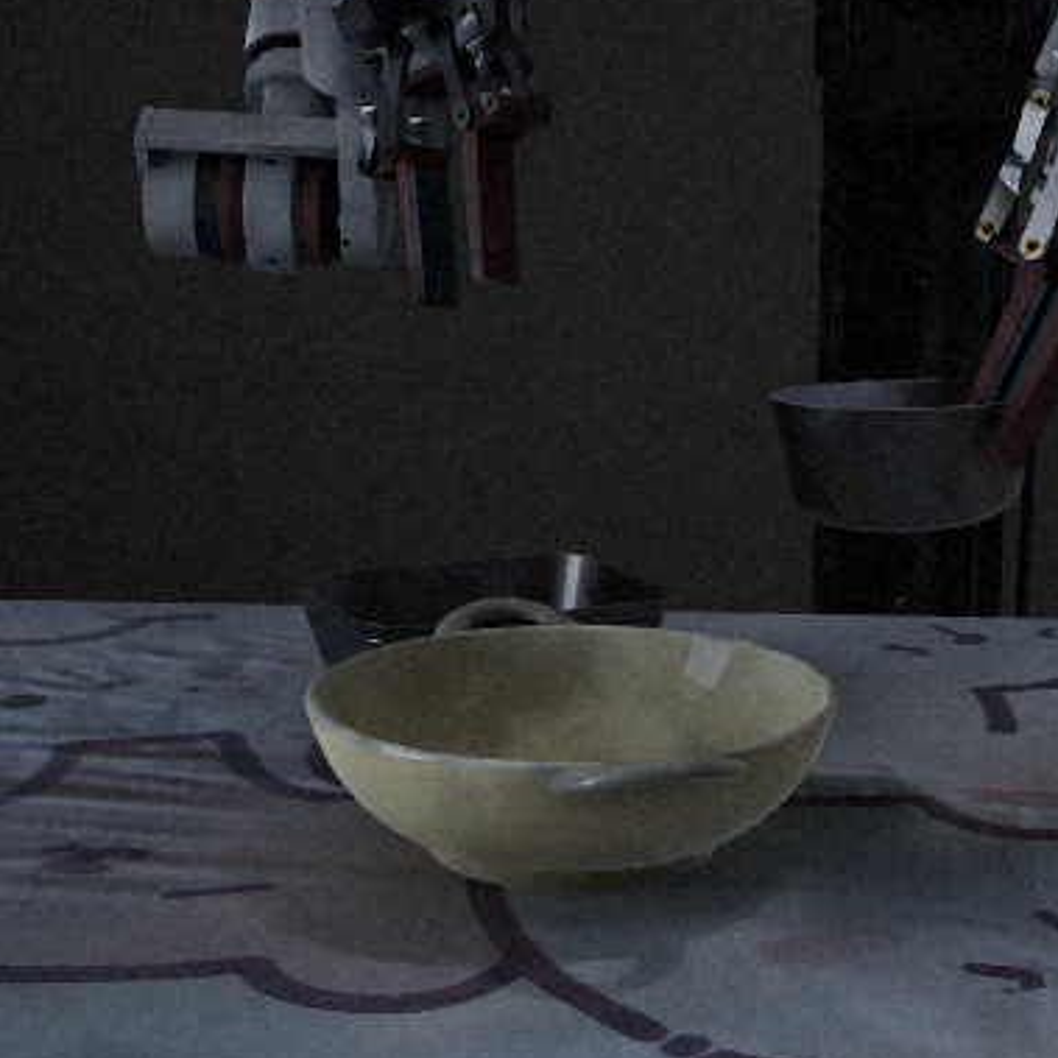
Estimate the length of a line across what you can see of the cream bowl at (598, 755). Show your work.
Real size ≈ 16.1 cm
Edges: (304, 703), (789, 794)
Size in pixels = √((789 - 304)² + (794 - 703)²) = 493 px
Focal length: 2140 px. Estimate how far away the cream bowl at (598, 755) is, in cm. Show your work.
Distance = focal length · real size / size in pixels = 2140 · 16.1 / 493 = 69.9 cm
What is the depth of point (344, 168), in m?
1.17
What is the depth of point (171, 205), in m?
1.18
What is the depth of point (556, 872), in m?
0.67
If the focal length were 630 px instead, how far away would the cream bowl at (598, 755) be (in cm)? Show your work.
Distance = focal length · real size / size in pixels = 630 · 16.1 / 493 = 20.6 cm
